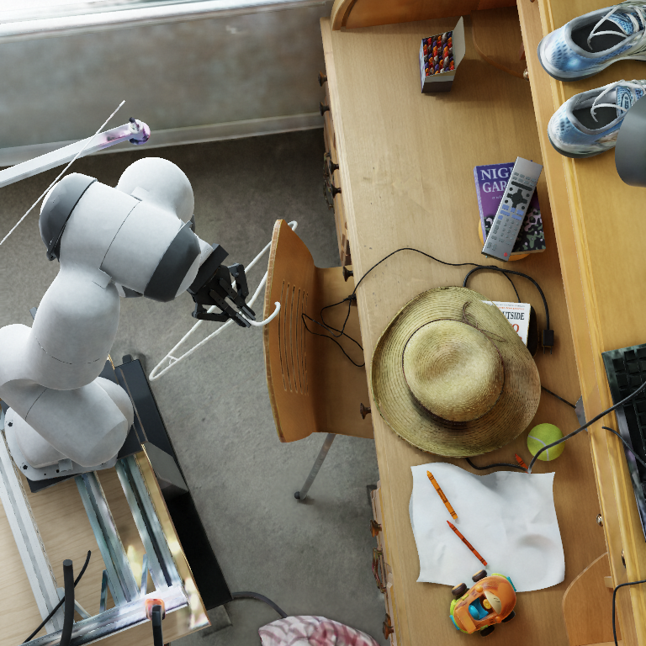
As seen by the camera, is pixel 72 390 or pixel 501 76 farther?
pixel 501 76

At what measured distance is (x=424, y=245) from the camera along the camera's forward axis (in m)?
2.25

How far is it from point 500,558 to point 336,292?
70.8 cm

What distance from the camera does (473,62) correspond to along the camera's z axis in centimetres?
231.3

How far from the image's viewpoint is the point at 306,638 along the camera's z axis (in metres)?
2.81

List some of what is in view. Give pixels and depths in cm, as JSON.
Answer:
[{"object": "orange toy", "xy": [495, 588], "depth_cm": 208.2}, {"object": "white paper sheet", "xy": [534, 549], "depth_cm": 215.1}, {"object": "white book", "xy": [512, 311], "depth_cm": 217.9}, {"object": "white coat hanger", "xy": [164, 359], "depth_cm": 232.0}, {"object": "straw hat", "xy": [480, 380], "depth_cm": 207.2}, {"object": "remote control", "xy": [497, 245], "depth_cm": 215.8}]

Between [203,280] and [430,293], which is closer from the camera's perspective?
[203,280]

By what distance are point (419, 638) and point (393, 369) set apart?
1.548 feet

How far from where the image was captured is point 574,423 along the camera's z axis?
219.3cm

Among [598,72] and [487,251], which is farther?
[487,251]

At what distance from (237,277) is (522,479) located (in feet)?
2.02

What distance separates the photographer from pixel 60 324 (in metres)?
1.57

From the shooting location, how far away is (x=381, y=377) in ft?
7.22

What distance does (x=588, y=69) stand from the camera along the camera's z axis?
6.014ft

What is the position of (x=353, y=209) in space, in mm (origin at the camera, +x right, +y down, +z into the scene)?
(57, -210, 2261)

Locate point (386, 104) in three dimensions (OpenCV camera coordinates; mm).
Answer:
(120, -411, 2298)

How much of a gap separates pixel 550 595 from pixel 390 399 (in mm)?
441

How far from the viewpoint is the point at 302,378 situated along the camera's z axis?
2390 mm
